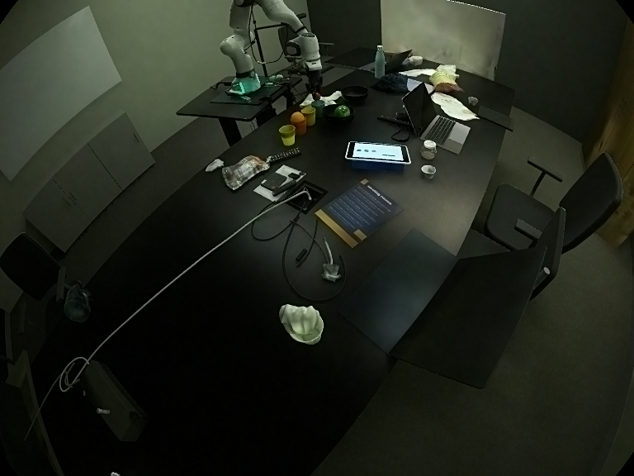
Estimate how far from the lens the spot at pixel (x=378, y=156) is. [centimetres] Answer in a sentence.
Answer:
The distance from the camera to the spot at pixel (x=378, y=156) comes out to 102.2 cm.
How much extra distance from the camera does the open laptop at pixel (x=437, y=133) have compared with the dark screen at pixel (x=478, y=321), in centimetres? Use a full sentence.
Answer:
Along the optical axis, the open laptop at pixel (x=437, y=133) is offset behind the dark screen at pixel (x=478, y=321) by 68.3 cm.
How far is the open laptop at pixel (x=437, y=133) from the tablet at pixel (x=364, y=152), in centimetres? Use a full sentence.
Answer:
The real-world distance between the open laptop at pixel (x=437, y=133) and the tablet at pixel (x=364, y=152) is approximately 46.6 cm.
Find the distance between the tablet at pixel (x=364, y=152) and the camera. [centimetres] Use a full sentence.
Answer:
The picture puts the tablet at pixel (x=364, y=152) at a depth of 105.7 cm.
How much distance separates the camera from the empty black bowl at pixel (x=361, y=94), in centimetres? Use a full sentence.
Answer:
From the viewpoint of this photo, the empty black bowl at pixel (x=361, y=94) is 146.8 cm away.
